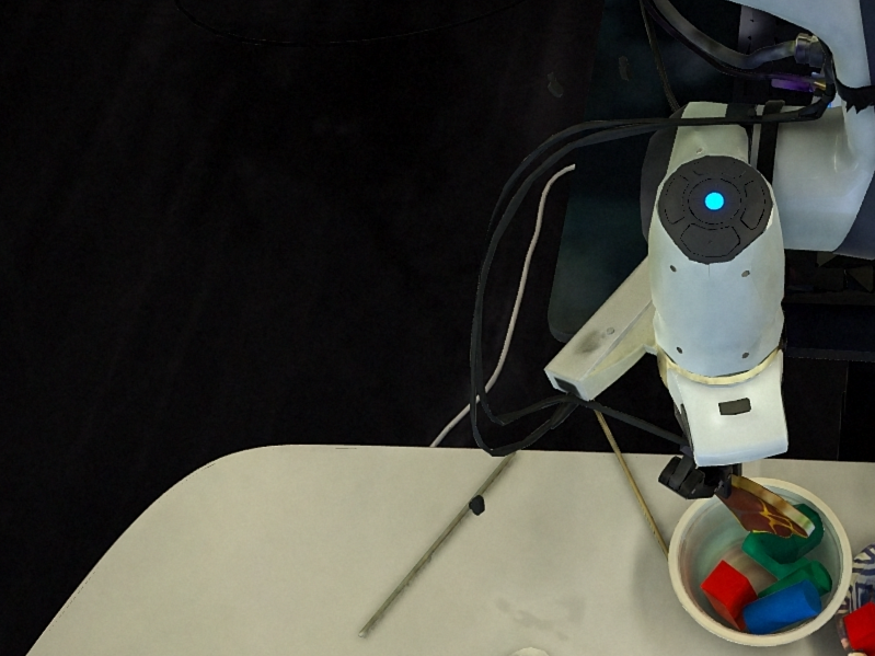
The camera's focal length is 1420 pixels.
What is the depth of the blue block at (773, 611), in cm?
118.6
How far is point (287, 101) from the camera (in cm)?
266.5
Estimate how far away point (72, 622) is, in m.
1.270
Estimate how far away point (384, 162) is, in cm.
256.3
